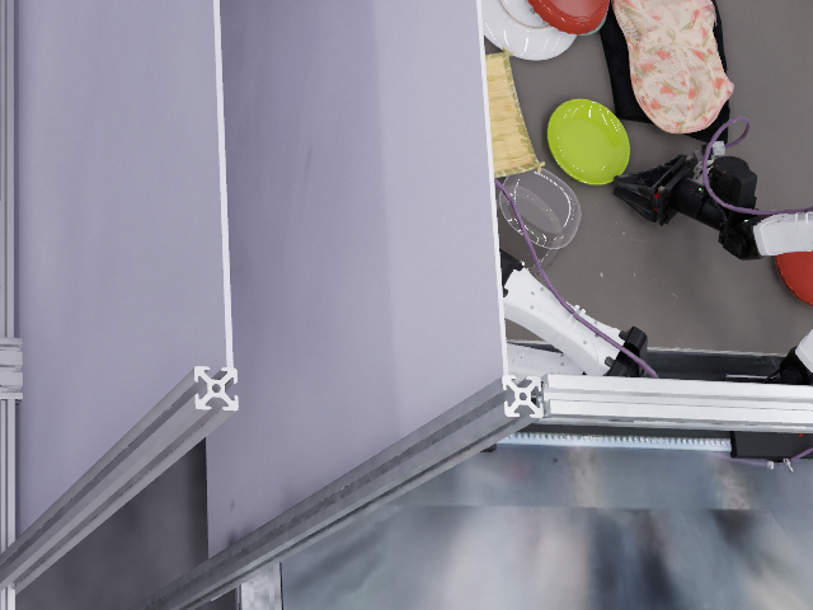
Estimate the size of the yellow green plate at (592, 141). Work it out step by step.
Actual size ≈ 15.2 cm
Edge pixels: (555, 109), (620, 174)
Size in pixels = √((620 - 555)² + (174 - 109)²) = 92 px
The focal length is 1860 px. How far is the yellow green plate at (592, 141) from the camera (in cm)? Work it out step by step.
Depth = focal length · actual size / size in pixels = 1860 · 15.2 / 92 = 307.3 cm
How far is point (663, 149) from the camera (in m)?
3.148
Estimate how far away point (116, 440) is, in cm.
208.5
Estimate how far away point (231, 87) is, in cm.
277.6
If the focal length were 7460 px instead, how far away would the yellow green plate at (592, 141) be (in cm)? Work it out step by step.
Depth = focal length · actual size / size in pixels = 7460 · 15.2 / 92 = 1232.5 cm
